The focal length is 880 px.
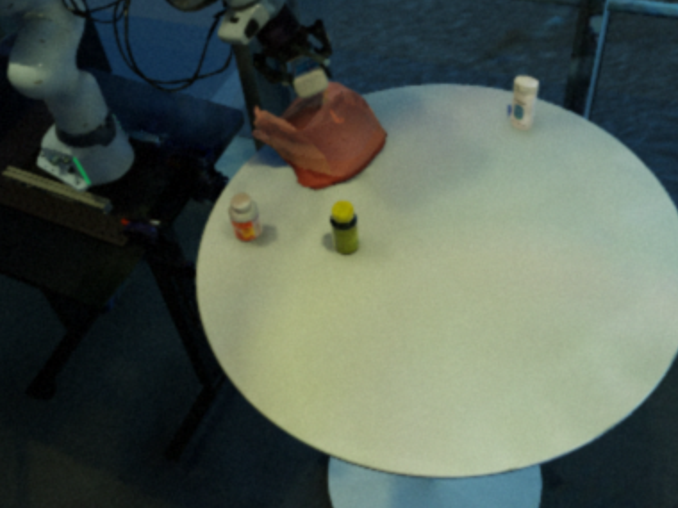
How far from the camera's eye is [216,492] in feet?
8.27

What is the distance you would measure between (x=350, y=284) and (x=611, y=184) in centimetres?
54.0

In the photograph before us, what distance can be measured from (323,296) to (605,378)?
50.5 centimetres

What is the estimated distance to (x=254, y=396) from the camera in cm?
150.7

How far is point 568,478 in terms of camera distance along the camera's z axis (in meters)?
2.47

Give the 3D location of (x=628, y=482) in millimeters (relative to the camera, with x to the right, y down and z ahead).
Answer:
(792, 628, 2453)

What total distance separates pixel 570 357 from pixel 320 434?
441 mm

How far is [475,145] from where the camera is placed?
182.7cm

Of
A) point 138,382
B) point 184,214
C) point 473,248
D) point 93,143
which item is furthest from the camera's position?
point 184,214

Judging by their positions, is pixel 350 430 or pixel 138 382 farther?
pixel 138 382

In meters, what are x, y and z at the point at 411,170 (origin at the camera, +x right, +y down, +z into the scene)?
(0.143, -0.168, 1.799)

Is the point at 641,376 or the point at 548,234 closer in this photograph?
the point at 641,376

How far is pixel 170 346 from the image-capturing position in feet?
9.33

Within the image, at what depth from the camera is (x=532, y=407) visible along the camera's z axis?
1.46 meters

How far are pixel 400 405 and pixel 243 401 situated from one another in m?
1.30

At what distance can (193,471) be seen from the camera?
2568mm

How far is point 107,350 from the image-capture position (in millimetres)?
2854

